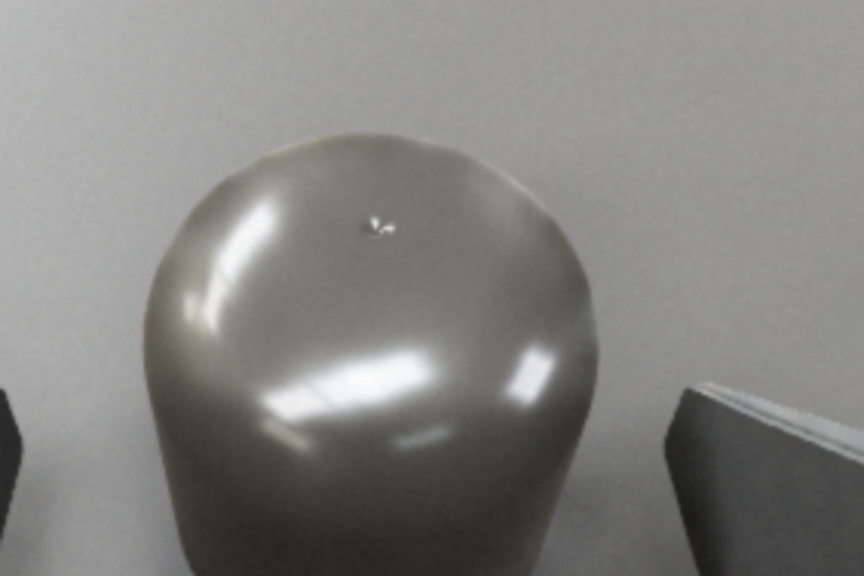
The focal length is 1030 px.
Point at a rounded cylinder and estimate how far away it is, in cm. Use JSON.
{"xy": [421, 381], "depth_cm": 9.6}
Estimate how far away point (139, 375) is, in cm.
15.6
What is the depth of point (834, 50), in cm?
20.9
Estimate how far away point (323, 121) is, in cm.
19.4
